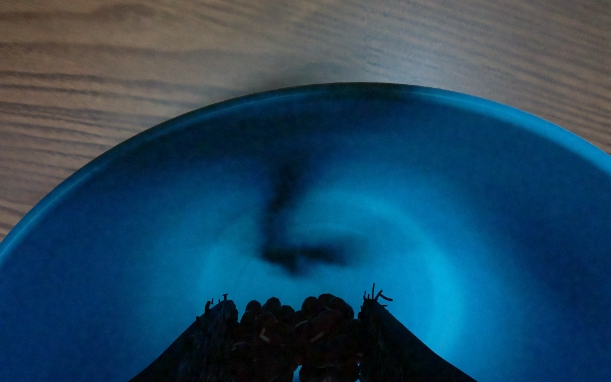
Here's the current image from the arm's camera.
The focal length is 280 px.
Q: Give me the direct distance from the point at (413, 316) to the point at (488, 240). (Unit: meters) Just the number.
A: 0.048
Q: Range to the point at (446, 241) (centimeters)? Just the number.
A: 11.2
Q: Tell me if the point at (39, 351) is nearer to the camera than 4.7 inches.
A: yes
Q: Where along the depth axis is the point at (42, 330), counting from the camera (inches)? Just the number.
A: 2.6
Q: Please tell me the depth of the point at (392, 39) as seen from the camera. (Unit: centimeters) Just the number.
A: 14.0
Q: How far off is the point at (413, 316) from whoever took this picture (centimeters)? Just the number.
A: 12.3
